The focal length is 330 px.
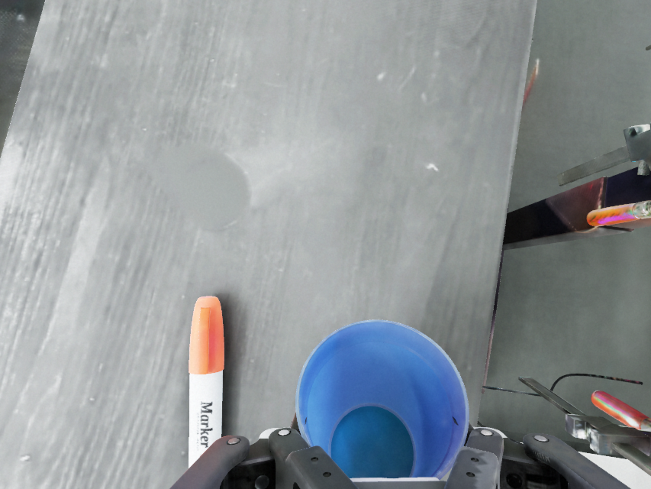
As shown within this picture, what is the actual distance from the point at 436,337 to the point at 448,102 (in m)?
0.184

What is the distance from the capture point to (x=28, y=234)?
264 millimetres

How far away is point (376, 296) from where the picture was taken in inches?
9.76

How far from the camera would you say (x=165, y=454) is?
0.805 ft

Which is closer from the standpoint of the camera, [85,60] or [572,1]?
[85,60]

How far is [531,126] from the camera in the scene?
40.14 inches

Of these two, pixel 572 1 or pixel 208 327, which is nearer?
pixel 208 327

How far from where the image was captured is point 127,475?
245mm

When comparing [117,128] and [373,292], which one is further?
[117,128]

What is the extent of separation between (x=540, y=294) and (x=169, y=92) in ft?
3.550

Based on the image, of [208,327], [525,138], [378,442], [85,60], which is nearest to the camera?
[378,442]

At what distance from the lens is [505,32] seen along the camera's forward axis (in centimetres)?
26.1

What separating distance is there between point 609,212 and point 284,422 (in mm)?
448

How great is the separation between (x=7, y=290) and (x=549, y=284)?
116.4 cm

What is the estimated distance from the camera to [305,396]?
156mm

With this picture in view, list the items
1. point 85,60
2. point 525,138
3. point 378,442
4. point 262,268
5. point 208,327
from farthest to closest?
point 525,138 > point 85,60 > point 262,268 > point 208,327 > point 378,442

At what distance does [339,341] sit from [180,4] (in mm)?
292

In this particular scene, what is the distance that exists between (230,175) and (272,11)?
0.138 metres

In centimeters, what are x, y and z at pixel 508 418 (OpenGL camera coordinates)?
(54.0, -51.2, -94.3)

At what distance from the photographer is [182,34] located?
0.273 metres

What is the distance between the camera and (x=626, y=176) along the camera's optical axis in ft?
1.440

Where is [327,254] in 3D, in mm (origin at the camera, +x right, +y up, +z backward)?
(2, -7, -252)

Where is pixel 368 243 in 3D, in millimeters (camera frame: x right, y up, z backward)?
(33, 1, -252)
